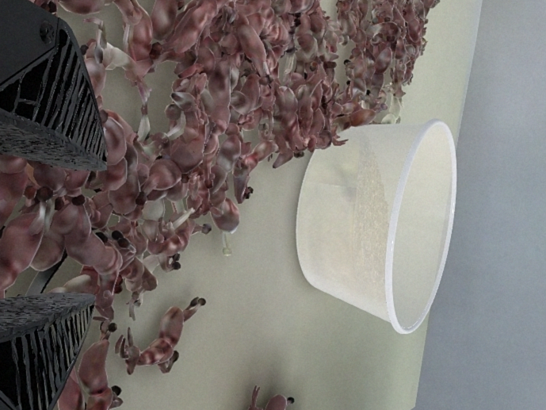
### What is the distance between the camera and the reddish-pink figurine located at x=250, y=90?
35.1 centimeters

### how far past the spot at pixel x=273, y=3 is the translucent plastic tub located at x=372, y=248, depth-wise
5.6 centimeters

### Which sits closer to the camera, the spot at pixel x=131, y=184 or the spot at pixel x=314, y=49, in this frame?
the spot at pixel x=131, y=184

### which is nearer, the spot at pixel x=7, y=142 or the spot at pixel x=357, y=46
the spot at pixel x=7, y=142

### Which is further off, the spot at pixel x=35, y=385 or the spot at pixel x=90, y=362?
the spot at pixel x=90, y=362

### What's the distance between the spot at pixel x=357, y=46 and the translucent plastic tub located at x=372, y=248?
15.1 centimeters

